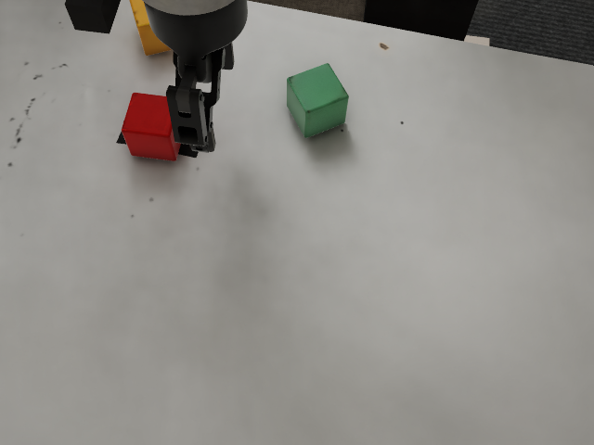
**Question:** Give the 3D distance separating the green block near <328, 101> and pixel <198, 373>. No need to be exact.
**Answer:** Around 11 in.

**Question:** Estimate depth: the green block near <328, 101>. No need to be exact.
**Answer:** Maybe 26 in.

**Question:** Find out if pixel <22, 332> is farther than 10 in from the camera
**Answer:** yep

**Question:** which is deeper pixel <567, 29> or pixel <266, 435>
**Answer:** That would be pixel <567, 29>.

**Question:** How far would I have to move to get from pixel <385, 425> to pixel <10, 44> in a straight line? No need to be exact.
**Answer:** Looks like 22 in.

